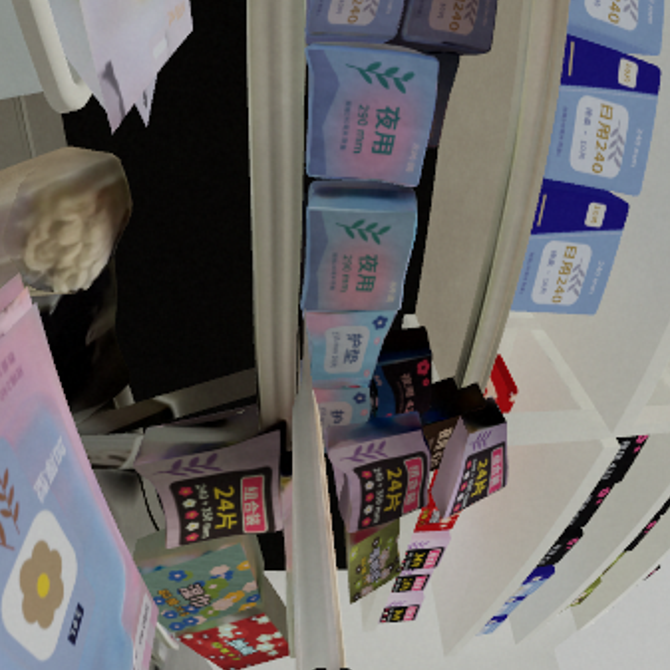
Q1. Would the spot at pixel column 331, row 86 be farther from the viewpoint than the lilac pad pack located at column 205, row 480? (Y/N)
A1. N

Q2. What's the camera depth reading for the spot at pixel column 98, row 523 (cm)?
A2. about 31.8cm

Q3. Depth reading at the spot at pixel column 175, row 333 (cm)?
A3. about 95.8cm

Q4. Give the depth of the spot at pixel column 66, row 207 relative to the camera. I need it in cm.
A4. about 42.2cm

